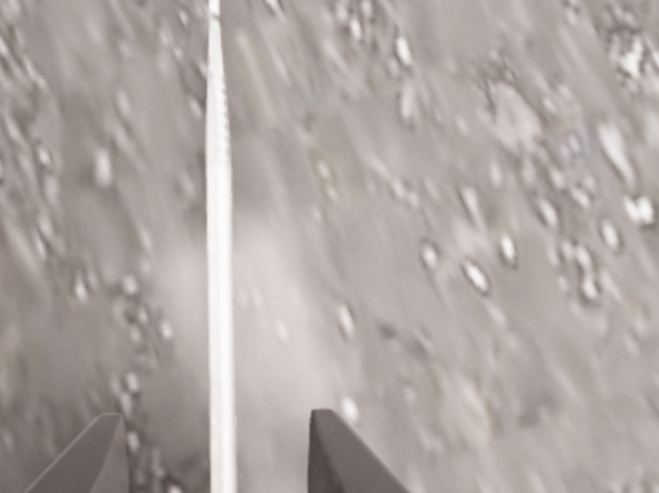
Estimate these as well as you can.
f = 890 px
Query: How far back from the lens is the surface at x=211, y=56?
Result: The range from the camera to the surface at x=211, y=56 is 14.6 cm.
Query: Between the surface at x=117, y=429 and the surface at x=209, y=282, which is further from where the shot was taken?
Result: Between the surface at x=117, y=429 and the surface at x=209, y=282, the one that lies farther from the camera is the surface at x=209, y=282.
Query: Give me the range from the camera to the surface at x=213, y=139.
Result: The estimated depth of the surface at x=213, y=139 from the camera is 14.2 cm.
Query: please estimate depth for the surface at x=105, y=481
Result: The surface at x=105, y=481 has a depth from the camera of 9.2 cm.
Query: Which object has the greater depth, the surface at x=213, y=157 or the surface at x=353, y=457?
Result: Of the surface at x=213, y=157 and the surface at x=353, y=457, the camera is farther from the surface at x=213, y=157.
